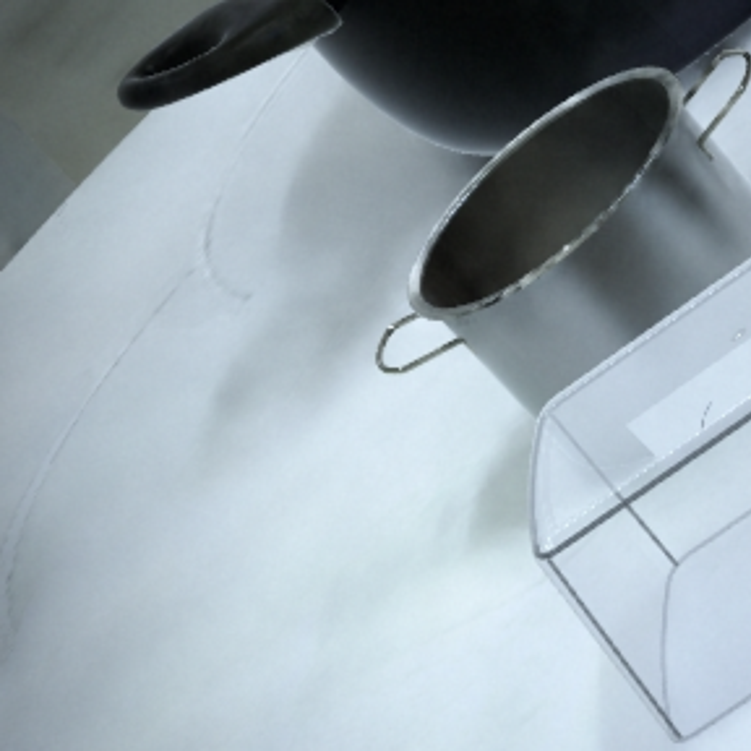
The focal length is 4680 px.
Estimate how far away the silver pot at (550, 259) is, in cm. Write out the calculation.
Real span ≈ 10.8 cm
Edges: (398, 375), (712, 138)
Apparent span = √((712 − 398)² + (375 − 138)²) = 393 px
Distance from the camera = focal length × real span / apparent span = 4680 × 10.8 / 393 = 128.6 cm
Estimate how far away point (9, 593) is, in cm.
154.8
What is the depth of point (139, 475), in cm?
154.7
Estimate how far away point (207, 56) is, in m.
1.436
